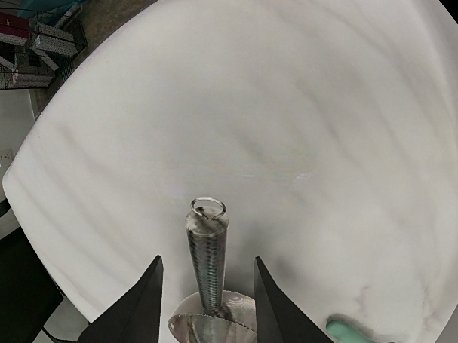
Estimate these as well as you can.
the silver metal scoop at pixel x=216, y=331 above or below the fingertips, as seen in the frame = below
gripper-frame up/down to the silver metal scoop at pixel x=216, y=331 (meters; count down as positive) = +0.147
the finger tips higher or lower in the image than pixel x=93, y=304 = higher
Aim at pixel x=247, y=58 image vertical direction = up
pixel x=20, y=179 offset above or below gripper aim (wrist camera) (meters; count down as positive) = -0.037
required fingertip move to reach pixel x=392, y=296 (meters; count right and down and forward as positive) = (+0.220, +0.089, +0.005)
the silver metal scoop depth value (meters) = 0.207
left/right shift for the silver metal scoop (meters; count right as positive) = +0.004
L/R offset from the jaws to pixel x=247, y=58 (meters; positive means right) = +0.027
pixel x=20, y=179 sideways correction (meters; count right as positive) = -0.283
